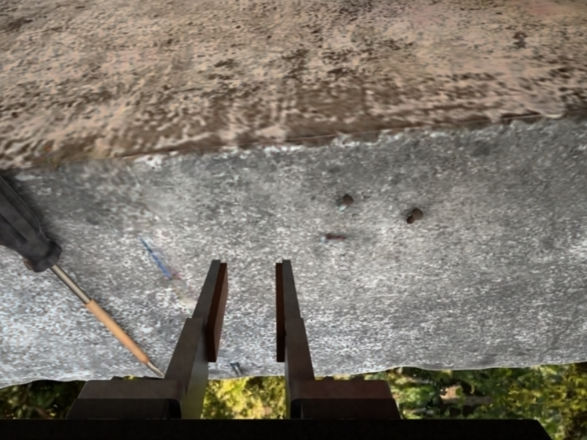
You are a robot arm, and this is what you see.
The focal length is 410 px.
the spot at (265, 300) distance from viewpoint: 27.5 cm
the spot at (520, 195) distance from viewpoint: 21.4 cm
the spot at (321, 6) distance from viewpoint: 30.3 cm
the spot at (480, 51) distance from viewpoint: 23.0 cm
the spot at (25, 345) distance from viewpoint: 30.7 cm
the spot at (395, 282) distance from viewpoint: 26.4 cm
